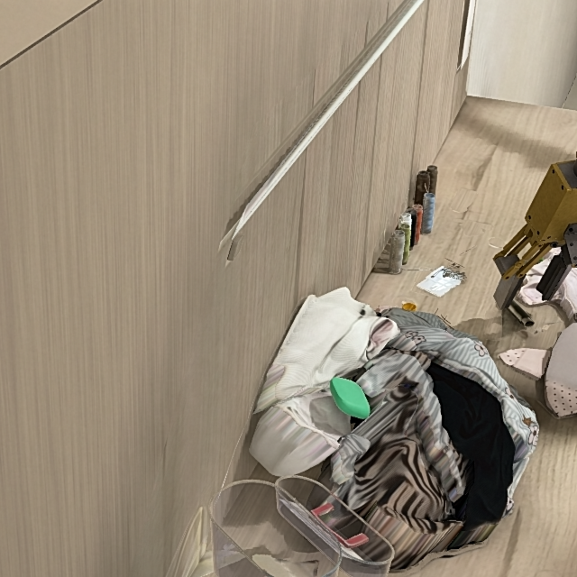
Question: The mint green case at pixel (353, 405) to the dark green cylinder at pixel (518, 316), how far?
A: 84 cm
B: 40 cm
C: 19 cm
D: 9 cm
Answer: B

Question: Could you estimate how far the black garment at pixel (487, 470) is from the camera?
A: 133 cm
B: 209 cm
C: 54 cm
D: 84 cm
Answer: A

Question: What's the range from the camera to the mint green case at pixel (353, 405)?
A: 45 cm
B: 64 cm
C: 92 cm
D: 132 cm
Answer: D

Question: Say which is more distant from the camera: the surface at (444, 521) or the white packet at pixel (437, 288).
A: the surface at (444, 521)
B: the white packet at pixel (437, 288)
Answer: B

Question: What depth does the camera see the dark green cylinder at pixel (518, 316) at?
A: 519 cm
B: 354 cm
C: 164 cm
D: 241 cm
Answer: C

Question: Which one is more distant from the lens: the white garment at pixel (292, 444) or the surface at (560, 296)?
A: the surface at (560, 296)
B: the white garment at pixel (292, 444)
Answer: A

